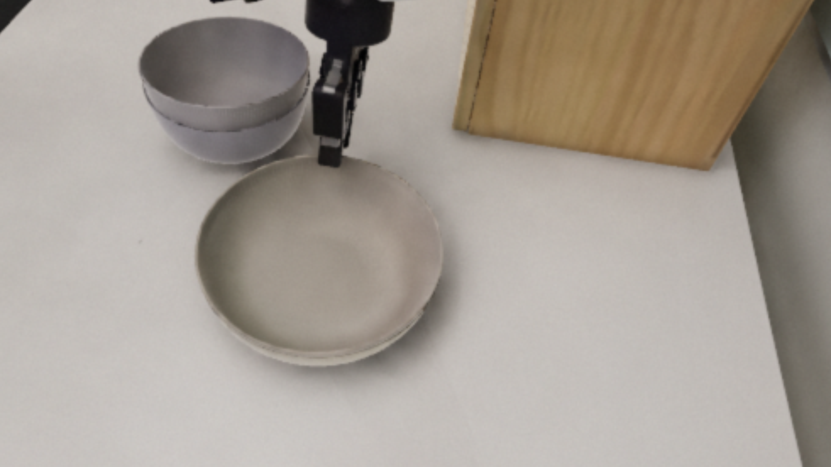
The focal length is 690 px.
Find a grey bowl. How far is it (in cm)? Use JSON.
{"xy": [214, 75], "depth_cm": 78.1}
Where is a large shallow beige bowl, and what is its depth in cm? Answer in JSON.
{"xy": [368, 246], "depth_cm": 67.1}
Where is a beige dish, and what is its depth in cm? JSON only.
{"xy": [312, 361], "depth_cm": 55.7}
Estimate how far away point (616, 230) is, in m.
0.73
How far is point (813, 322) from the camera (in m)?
0.70
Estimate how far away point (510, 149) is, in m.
0.80
